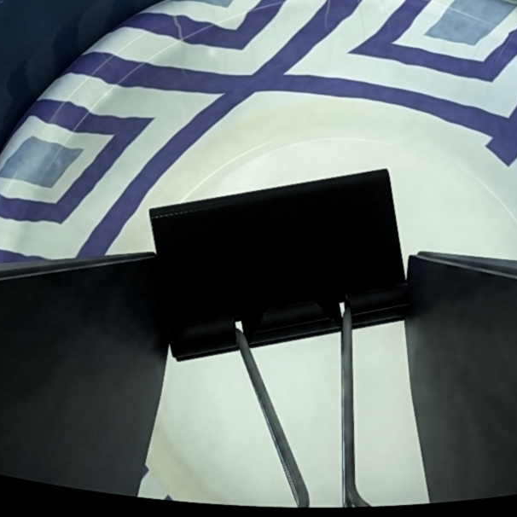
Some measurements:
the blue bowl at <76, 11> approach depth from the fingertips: 3 inches
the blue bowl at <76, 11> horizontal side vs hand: Left
